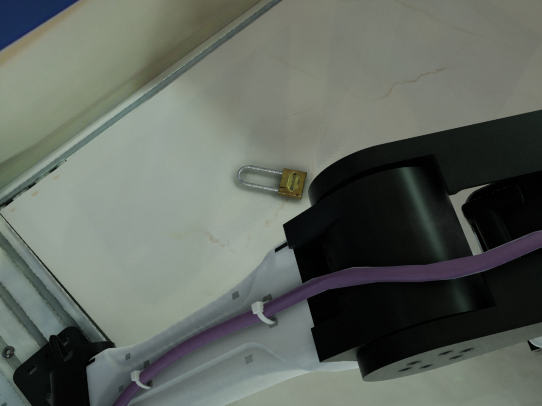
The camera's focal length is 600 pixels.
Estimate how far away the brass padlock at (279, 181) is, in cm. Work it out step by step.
Real size: about 7.5 cm
Endpoints: (237, 173), (304, 186)
Size in pixels = sqrt((304 - 237)^2 + (186 - 173)^2) = 68 px
Distance from the camera = focal length * real size / size in pixels = 600 * 7.5 / 68 = 66.2 cm
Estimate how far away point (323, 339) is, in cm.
25.3
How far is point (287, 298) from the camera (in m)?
0.27
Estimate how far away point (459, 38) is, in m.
0.73
